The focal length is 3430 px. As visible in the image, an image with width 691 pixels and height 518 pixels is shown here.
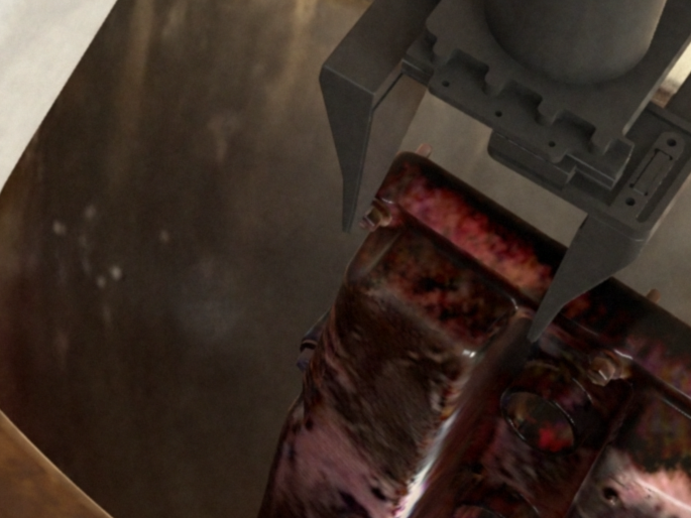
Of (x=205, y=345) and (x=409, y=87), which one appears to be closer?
(x=409, y=87)

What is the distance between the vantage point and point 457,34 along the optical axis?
111.8cm

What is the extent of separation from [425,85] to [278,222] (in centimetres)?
49.1

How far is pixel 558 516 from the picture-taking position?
1296mm

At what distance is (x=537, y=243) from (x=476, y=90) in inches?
3.92

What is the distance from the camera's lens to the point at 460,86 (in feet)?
3.65

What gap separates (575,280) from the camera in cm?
114.0

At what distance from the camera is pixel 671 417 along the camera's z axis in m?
1.18

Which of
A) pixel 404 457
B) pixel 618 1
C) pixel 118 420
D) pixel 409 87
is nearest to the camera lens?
pixel 618 1

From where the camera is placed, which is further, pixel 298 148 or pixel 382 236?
pixel 298 148

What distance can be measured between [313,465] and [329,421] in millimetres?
29

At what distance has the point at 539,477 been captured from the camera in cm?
128.4

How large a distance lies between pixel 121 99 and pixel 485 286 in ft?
1.28

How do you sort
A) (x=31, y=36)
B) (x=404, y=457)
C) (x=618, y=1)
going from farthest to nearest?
(x=404, y=457) > (x=618, y=1) > (x=31, y=36)

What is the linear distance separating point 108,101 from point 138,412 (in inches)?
5.68

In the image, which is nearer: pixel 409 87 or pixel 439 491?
pixel 409 87

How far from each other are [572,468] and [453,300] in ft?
0.37

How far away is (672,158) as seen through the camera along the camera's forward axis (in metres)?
1.13

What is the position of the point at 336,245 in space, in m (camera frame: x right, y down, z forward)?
(-0.004, -0.006, 1.624)

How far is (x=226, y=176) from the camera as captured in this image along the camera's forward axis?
1591 millimetres

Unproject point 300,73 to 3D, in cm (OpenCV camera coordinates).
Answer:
(-2.1, -8.7, 160.3)

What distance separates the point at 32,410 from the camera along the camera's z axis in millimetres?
1512

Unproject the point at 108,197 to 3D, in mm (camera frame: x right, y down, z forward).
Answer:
(-107, -28, 1547)
